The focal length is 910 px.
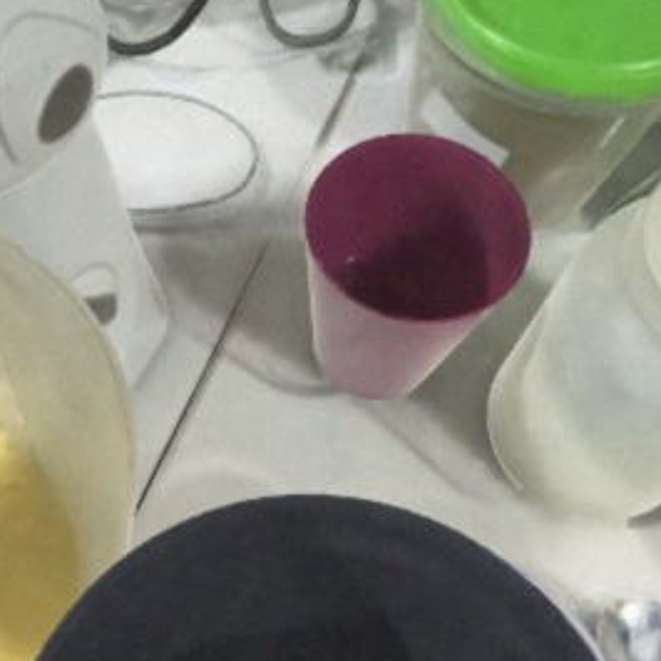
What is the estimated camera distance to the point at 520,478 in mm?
422

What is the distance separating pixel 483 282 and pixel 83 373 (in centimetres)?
18.5

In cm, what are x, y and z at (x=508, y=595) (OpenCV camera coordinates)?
(2.4, 3.5, 12.1)

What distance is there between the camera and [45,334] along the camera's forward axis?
31.4 centimetres

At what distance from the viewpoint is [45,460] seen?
35.0 centimetres

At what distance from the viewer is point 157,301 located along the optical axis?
0.43 m

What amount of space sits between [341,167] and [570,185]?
0.14 m

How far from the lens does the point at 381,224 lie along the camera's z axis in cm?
43.0

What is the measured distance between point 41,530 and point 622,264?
0.24 m

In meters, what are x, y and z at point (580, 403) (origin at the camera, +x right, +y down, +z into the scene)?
(0.094, 0.029, 0.356)

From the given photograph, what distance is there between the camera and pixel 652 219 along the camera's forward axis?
32.1 cm

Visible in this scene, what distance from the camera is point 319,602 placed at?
0.15 meters

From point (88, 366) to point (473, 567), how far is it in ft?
0.67

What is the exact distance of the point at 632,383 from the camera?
12.94 inches
